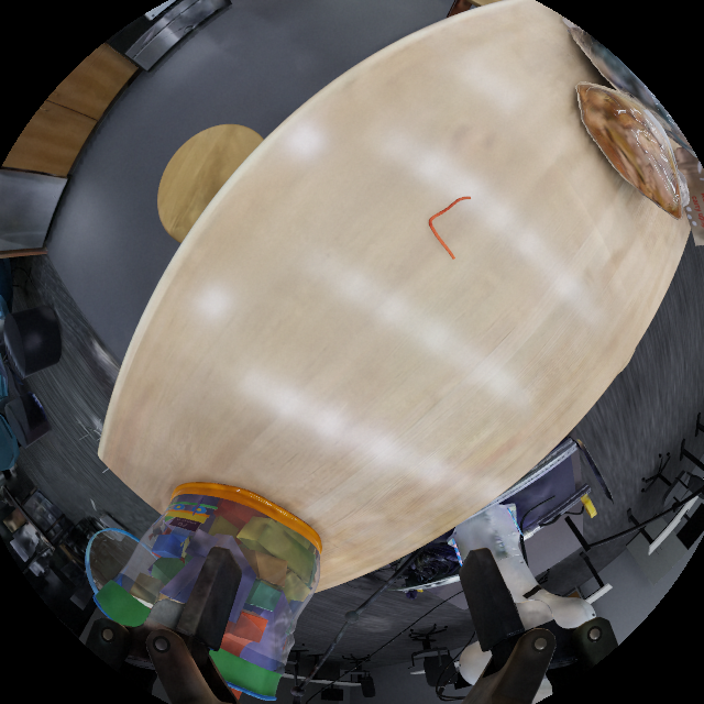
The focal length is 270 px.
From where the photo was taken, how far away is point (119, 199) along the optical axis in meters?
1.054

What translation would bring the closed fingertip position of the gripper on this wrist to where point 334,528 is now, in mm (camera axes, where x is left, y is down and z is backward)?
(28, 216, -296)

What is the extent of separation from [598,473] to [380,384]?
0.522 m

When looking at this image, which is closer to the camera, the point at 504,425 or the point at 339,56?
the point at 504,425

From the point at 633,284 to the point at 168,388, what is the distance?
71.2cm

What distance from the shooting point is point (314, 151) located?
0.756 feet

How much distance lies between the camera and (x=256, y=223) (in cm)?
25.4

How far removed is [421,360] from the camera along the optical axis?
0.973 feet

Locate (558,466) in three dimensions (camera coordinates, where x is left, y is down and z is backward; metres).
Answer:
(-0.494, 0.275, -0.484)

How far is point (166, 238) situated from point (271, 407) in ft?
4.576

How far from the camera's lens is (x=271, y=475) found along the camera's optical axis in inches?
13.77

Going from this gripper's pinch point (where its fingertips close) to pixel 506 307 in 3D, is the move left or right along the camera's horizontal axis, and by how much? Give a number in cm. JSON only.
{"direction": "right", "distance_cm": 17.8}

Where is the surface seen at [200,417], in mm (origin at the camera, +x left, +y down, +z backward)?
(204, 88, -324)

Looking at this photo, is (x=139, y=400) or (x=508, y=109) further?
(x=139, y=400)

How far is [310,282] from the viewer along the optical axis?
27.3 centimetres

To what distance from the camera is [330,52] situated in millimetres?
829

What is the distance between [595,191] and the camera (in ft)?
0.732

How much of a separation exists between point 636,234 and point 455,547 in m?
0.718

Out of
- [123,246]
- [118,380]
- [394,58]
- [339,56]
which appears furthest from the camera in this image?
[123,246]

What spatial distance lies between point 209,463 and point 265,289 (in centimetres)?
27.3

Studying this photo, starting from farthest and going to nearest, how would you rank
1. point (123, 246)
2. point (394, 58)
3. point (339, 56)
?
point (123, 246)
point (339, 56)
point (394, 58)

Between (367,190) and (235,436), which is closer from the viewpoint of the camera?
(367,190)

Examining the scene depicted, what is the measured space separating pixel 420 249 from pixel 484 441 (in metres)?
0.263

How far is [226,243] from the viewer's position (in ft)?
0.852

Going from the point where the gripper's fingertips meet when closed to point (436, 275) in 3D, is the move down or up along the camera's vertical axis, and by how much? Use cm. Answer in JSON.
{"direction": "up", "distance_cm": 15.4}

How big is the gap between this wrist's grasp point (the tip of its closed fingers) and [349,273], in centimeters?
23.8

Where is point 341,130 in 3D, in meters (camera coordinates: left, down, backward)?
(0.011, -0.234, -0.223)
